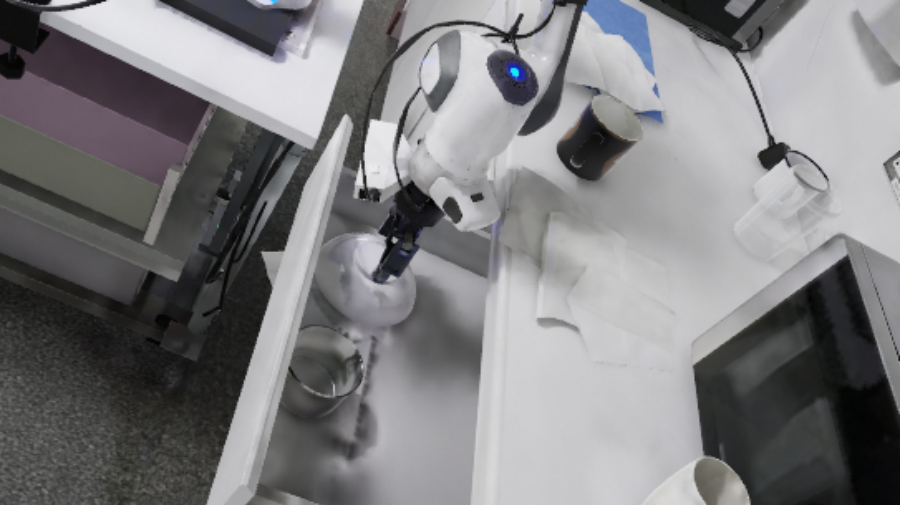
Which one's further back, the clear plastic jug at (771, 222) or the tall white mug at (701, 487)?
The clear plastic jug is deeper.
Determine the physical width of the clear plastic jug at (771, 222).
Probably around 0.084 m.
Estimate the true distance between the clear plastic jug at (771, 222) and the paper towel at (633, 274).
0.290 m or so.
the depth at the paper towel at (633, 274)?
1.129 m.
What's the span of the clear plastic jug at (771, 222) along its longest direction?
Somewhere around 0.157 m.
